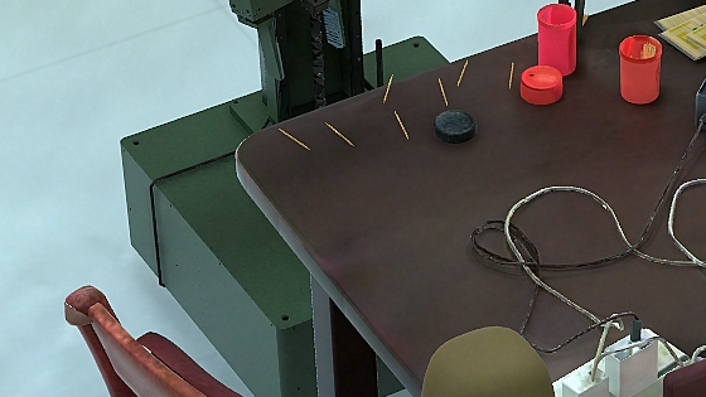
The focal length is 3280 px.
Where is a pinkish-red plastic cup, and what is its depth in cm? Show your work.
Pixel: (551, 44)
Endpoints: (538, 39), (576, 39)
Apparent size = 576 − 538 = 38 px
Real size ≈ 4.6 cm
Depth = focal length × real size / apparent size = 3280 × 4.6 / 38 = 397.1 cm
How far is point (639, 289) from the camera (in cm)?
367.2
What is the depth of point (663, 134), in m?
3.902
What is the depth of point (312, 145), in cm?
390.7
